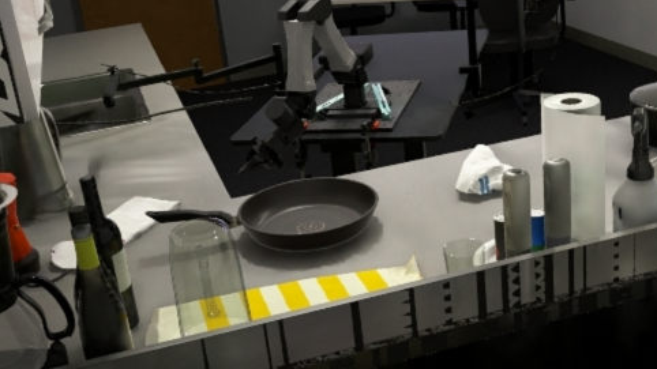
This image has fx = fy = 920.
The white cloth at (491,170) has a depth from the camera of 2.13 metres.
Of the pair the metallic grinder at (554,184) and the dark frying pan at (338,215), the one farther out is the dark frying pan.
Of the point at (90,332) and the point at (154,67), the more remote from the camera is the point at (154,67).
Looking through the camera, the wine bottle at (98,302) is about 1.45 metres away.
